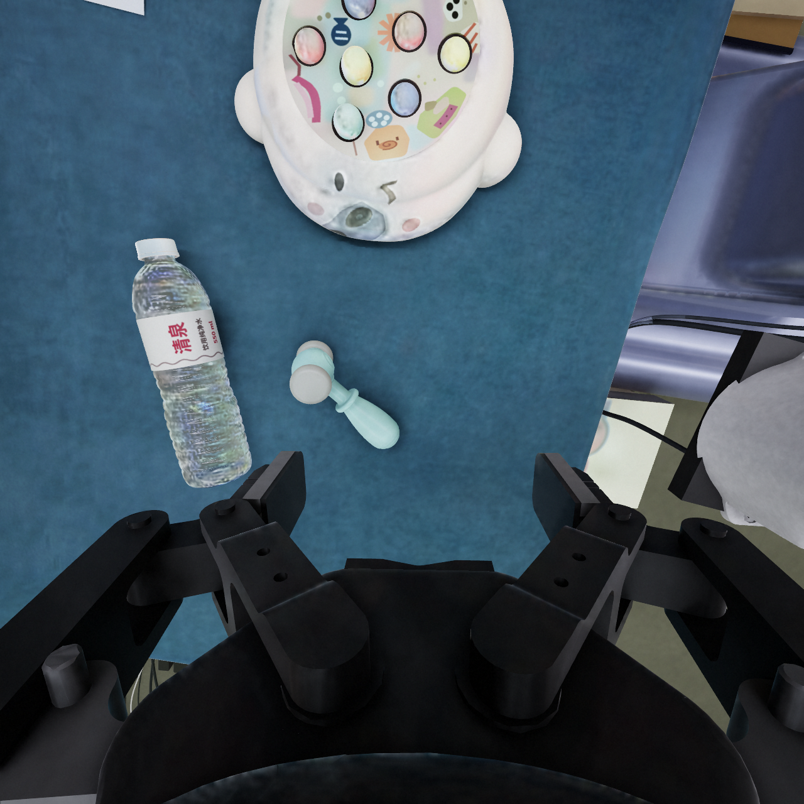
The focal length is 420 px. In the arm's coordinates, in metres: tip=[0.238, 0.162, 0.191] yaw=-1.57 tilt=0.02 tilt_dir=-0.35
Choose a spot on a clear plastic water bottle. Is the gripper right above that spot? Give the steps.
Clear plastic water bottle: pixel (188, 342)
Spot straight below the gripper: (416, 359)
Gap right in the image ≈ -0.193 m
Gap up in the image ≈ 0.024 m
Image right, in the arm's axes = (cos(yaw), sin(yaw)) = (cos(-1.57), sin(-1.57)) = (0.001, -1.000)
Image up, in the arm's axes = (-sin(yaw), cos(yaw)) = (1.000, 0.001)
Move = gap right × image right + gap up × image up = -0.193 × (0.001, -1.000) + 0.024 × (1.000, 0.001) = (0.024, 0.193) m
New position = tip + move = (0.238, 0.162) + (0.024, 0.193) = (0.262, 0.355) m
Length of the move = √(0.024² + 0.193²) = 0.194 m
Lined up (within 0.02 m)? 0.194 ≥ 0.02, so no
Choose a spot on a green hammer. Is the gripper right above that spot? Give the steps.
Green hammer: pixel (307, 376)
Spot straight below the gripper: (416, 359)
Gap right in the image ≈ -0.088 m
Gap up in the image ≈ -0.001 m
Image right, in the arm's axes = (cos(yaw), sin(yaw)) = (cos(-1.57), sin(-1.57)) = (0.001, -1.000)
Image up, in the arm's axes = (-sin(yaw), cos(yaw)) = (1.000, 0.001)
Move = gap right × image right + gap up × image up = -0.088 × (0.001, -1.000) + (-0.001) × (1.000, 0.001) = (-0.001, 0.088) m
New position = tip + move = (0.238, 0.162) + (-0.001, 0.088) = (0.237, 0.250) m
Length of the move = √((-0.001)² + 0.088²) = 0.088 m
Lined up (within 0.02 m)? 0.088 ≥ 0.02, so no
